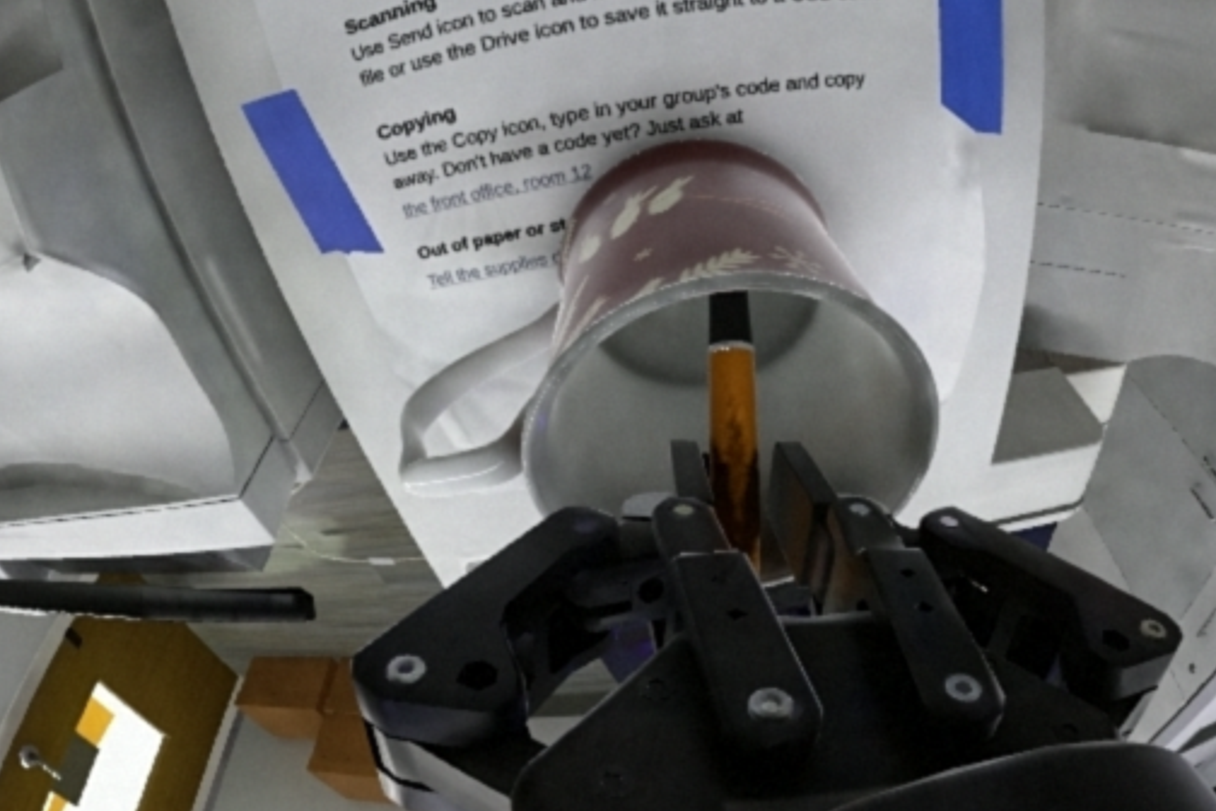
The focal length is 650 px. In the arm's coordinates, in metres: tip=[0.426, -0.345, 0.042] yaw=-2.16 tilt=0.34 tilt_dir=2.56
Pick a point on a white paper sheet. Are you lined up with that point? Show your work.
White paper sheet: at (437, 51)
Going straight down, the gripper lands at: (707, 343)
Error right in the picture: about -0.086 m
Error up in the picture: about 0.096 m
Picture right, in the arm's axes = (cos(yaw), sin(yaw)) = (cos(-2.16), sin(-2.16)) = (-0.556, -0.831)
Picture up, in the arm's axes = (-sin(yaw), cos(yaw)) = (0.831, -0.556)
Move = error right * picture right + error up * picture up = -0.086 * (-0.556, -0.831) + 0.096 * (0.831, -0.556) = (0.128, 0.018) m
New position = tip + move = (0.426, -0.345) + (0.128, 0.018) = (0.554, -0.327) m
Length of the move = sqrt(0.128^2 + 0.018^2) = 0.129 m
Lined up (within 0.02 m)? 0.129 >= 0.02, so no
